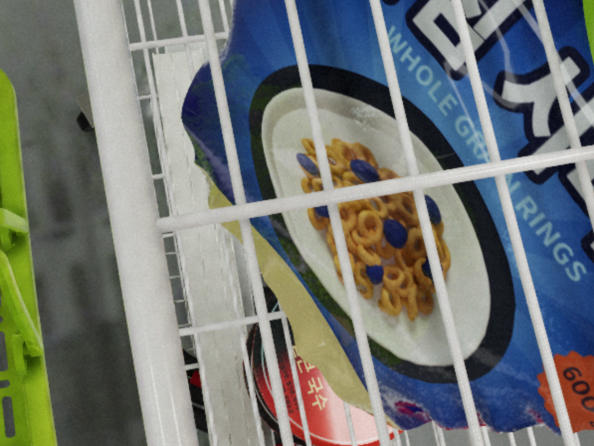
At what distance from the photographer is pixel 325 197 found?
252mm

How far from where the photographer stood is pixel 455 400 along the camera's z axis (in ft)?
1.316

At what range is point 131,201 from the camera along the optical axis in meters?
0.243

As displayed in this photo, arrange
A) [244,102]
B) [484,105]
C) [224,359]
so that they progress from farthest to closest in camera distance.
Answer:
[224,359] → [244,102] → [484,105]

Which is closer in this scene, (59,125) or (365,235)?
(365,235)

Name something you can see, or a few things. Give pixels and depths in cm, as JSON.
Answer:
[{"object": "snack rack", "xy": [151, 297], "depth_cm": 23.8}]

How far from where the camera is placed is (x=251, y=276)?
24.8cm

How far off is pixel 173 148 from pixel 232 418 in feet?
0.737

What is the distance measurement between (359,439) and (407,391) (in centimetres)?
22.7

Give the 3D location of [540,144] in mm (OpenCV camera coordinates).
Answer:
(84, -27, 333)

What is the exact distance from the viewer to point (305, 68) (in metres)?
0.263

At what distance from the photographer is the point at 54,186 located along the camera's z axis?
1.163 meters

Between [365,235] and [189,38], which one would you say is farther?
[189,38]

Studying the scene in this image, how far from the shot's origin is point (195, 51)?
819mm

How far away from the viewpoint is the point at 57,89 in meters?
1.190

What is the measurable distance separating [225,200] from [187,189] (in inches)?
12.20

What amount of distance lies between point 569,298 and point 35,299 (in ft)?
1.298

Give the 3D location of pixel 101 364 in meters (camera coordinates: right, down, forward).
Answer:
(-0.228, 0.166, 1.125)
